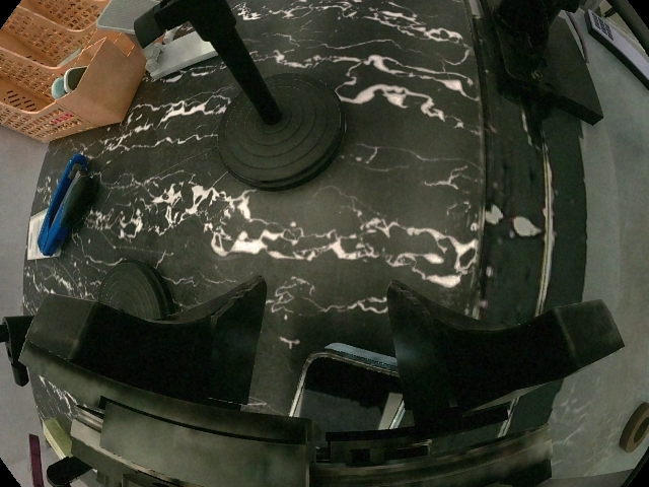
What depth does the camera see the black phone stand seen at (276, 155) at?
19.3 centimeters
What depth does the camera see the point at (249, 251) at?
21.0 centimeters
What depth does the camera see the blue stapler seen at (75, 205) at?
22.6 centimeters
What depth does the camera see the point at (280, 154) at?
19.3 centimeters
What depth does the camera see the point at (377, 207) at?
19.9 centimeters
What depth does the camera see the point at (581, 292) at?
16.4 centimeters
